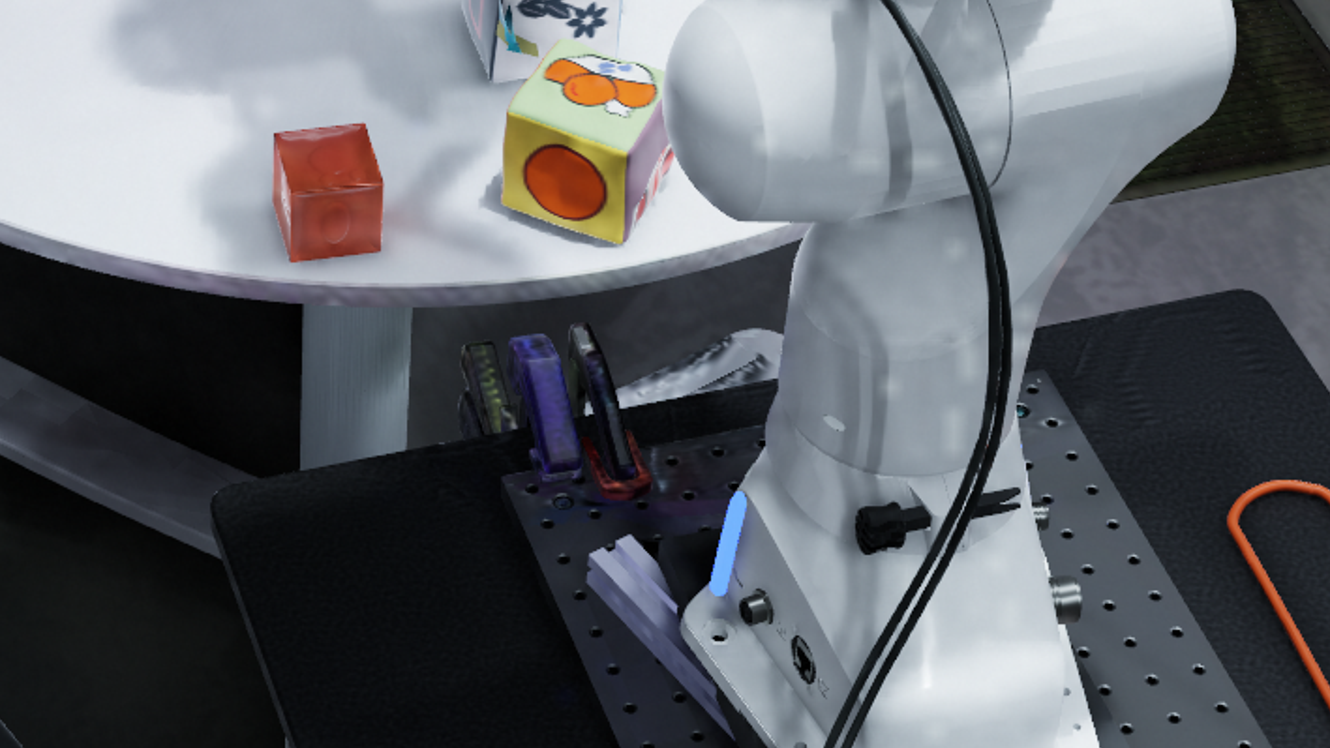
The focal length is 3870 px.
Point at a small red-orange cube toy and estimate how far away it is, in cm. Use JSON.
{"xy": [327, 209], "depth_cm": 216.1}
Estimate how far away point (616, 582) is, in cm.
190.1
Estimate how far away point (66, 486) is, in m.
3.061
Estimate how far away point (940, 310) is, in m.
1.692
